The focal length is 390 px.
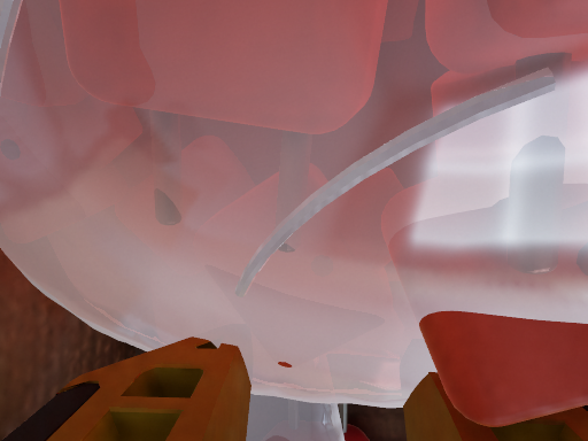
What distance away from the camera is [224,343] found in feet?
0.25

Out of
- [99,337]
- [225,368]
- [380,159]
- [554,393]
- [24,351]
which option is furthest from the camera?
[99,337]

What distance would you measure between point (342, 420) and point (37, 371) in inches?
3.52

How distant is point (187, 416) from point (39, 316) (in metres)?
0.06

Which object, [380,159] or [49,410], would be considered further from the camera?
[49,410]

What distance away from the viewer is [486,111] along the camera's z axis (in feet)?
0.06

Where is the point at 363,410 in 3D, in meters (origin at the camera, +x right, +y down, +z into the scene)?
(0.024, 0.065, 0.133)

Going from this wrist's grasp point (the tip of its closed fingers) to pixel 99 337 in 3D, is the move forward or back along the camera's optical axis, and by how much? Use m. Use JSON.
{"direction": "forward", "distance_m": 0.025}

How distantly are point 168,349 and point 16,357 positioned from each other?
0.04 metres

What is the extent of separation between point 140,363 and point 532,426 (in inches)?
2.44

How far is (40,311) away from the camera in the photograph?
9.4cm

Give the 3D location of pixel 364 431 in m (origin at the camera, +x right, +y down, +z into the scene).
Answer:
(0.025, 0.074, 0.137)

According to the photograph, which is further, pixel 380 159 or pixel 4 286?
pixel 4 286

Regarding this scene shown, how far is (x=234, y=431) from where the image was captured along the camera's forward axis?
72 millimetres

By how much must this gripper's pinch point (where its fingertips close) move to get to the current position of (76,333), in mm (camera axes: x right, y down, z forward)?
(-67, 3, 15)

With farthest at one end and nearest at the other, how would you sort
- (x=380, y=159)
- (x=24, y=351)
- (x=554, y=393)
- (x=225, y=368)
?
(x=24, y=351)
(x=225, y=368)
(x=554, y=393)
(x=380, y=159)

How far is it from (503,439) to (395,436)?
0.09 meters

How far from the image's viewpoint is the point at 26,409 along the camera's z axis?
0.299 feet

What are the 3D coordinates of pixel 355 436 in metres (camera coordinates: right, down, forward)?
(0.020, 0.071, 0.127)

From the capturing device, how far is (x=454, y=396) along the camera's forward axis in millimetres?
46

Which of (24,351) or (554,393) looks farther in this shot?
(24,351)

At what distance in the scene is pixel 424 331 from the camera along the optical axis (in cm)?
4.4

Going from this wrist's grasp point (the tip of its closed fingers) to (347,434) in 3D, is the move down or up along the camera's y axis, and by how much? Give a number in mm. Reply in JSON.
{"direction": "down", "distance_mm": 42}

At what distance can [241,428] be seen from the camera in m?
0.08

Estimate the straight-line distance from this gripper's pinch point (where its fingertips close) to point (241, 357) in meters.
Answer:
0.02

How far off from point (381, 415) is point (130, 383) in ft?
0.32

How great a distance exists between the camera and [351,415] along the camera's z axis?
135 millimetres
